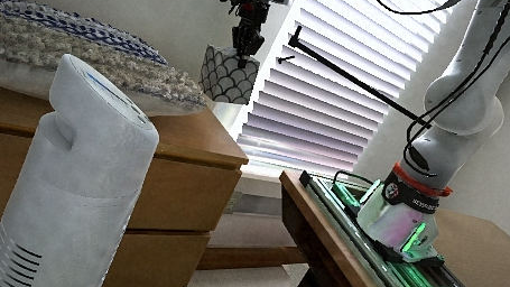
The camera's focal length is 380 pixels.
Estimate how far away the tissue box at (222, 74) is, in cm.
105.9
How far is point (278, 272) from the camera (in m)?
1.917
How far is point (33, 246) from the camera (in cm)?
40.9
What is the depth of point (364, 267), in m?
0.785
